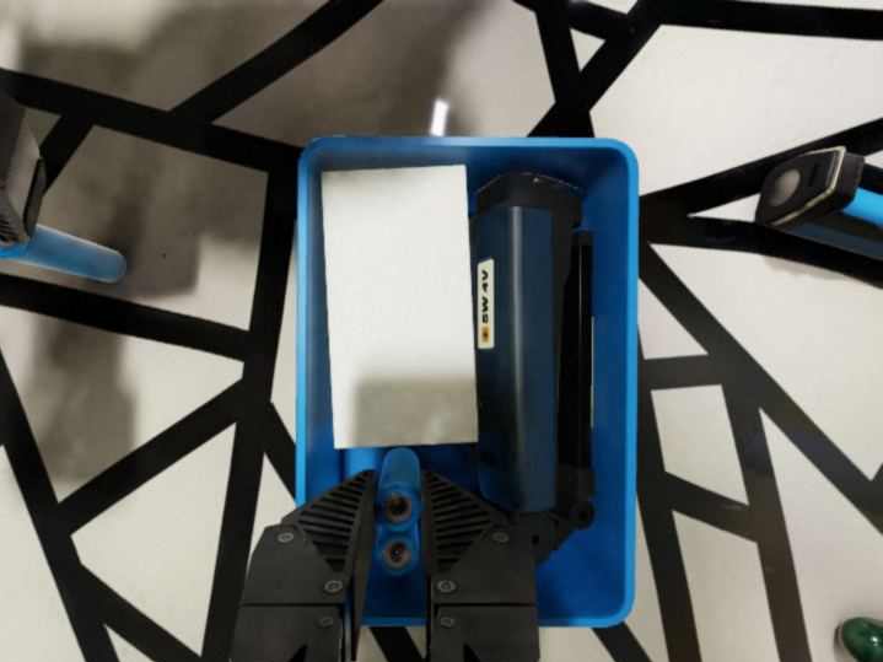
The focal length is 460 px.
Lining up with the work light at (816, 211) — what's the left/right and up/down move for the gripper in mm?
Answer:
Right by 207 mm, then up by 121 mm.
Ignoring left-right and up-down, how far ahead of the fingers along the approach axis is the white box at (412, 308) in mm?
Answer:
14 mm.
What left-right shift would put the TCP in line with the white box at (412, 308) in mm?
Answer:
Right by 5 mm.
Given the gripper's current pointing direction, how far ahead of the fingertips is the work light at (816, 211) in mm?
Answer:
67 mm.
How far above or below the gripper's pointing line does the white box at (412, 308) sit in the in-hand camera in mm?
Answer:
Up by 75 mm.
